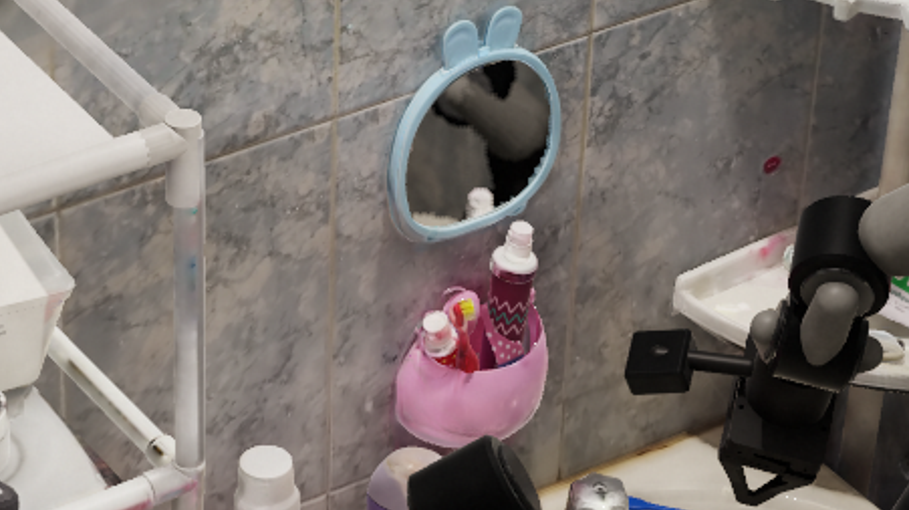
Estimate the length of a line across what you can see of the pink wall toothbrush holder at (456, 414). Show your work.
Real size ≈ 10.9 cm
Edge pixels: (397, 403), (547, 354)
Apparent size = sqrt((547 - 397)^2 + (403 - 354)^2) = 158 px
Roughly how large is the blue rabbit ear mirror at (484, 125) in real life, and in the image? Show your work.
Real size ≈ 14.3 cm
Edge pixels: (425, 241), (524, 48)
Apparent size = sqrt((524 - 425)^2 + (241 - 48)^2) = 217 px
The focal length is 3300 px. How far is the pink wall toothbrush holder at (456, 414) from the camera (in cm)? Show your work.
Depth = focal length * real size / apparent size = 3300 * 10.9 / 158 = 227.7 cm
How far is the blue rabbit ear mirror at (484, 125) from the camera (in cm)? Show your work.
Depth = focal length * real size / apparent size = 3300 * 14.3 / 217 = 217.5 cm
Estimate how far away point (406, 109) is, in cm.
212.0
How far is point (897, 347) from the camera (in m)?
2.302
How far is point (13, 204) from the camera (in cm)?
164.5
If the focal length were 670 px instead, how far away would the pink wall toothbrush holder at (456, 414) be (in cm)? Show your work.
Depth = focal length * real size / apparent size = 670 * 10.9 / 158 = 46.2 cm
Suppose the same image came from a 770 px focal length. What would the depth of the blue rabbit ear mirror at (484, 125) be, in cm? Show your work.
Depth = focal length * real size / apparent size = 770 * 14.3 / 217 = 50.7 cm
